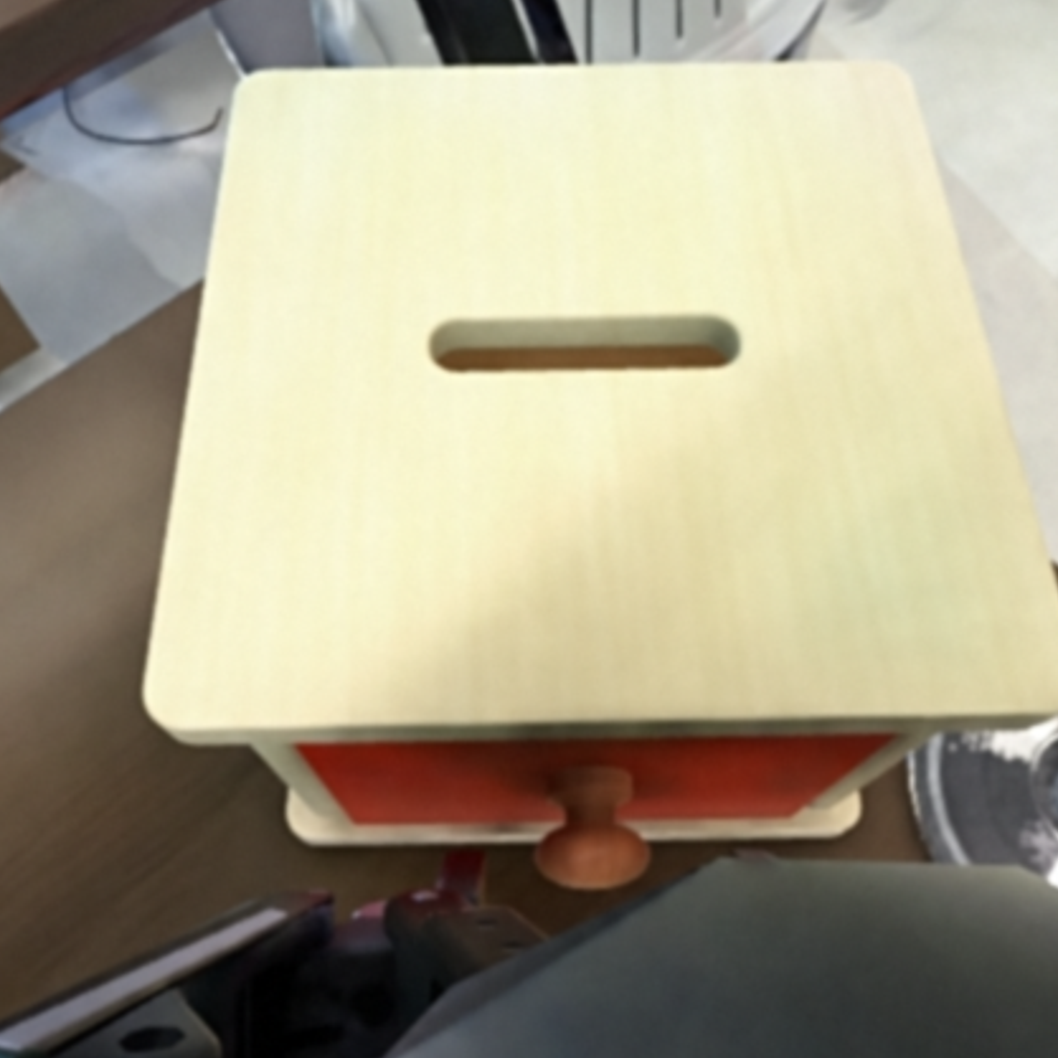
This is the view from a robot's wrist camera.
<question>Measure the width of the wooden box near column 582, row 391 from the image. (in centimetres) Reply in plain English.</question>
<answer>14.7 centimeters, roughly.</answer>
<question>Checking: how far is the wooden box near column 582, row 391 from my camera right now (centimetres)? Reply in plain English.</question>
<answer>Somewhere near 16.6 centimeters.</answer>
